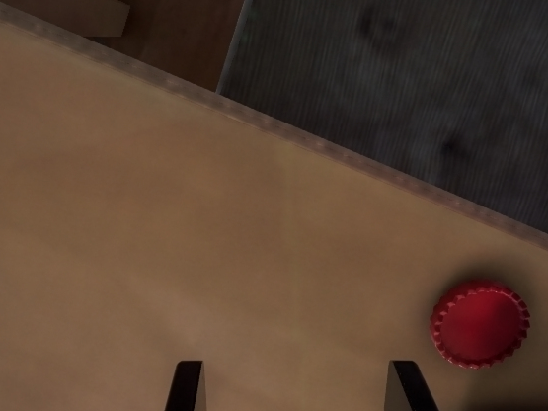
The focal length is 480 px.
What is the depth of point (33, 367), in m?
0.172
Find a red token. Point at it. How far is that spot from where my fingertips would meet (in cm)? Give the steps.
Where the fingertips would meet: at (294, 381), depth ≈ 13.5 cm
Red token: at (471, 333), depth ≈ 16.5 cm
Forward = object depth - fingertip depth = 16.5 - 13.5 = 3.0 cm
Right of the fingertips ≈ 6.3 cm
Down from the fingertips ≈ -0.6 cm
Distance = sqrt(forward^2 + right^2 + down^2) = sqrt(3.0^2 + 6.3^2 + (-0.6)^2) = 7.0 cm
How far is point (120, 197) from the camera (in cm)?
15.2
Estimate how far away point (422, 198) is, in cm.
15.4
